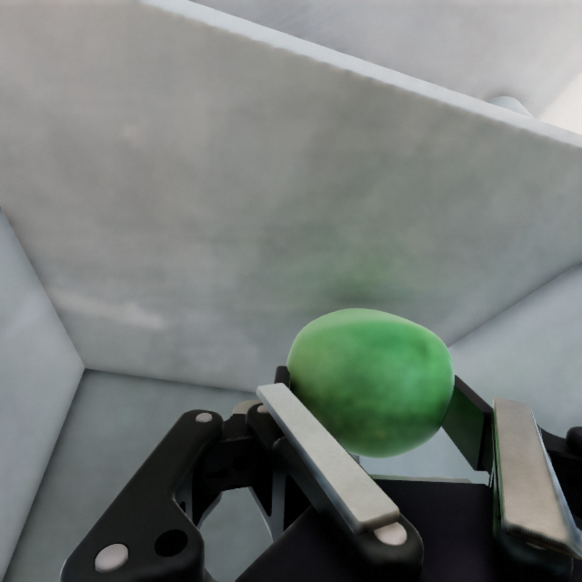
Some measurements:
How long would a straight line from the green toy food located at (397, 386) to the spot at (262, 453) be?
5.1 cm

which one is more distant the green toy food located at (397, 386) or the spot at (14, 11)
the green toy food located at (397, 386)

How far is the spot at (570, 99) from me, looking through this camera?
18.0 cm

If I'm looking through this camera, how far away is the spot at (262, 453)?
11.1 cm

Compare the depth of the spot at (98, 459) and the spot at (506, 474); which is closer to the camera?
the spot at (506, 474)

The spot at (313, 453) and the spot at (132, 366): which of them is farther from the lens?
the spot at (132, 366)

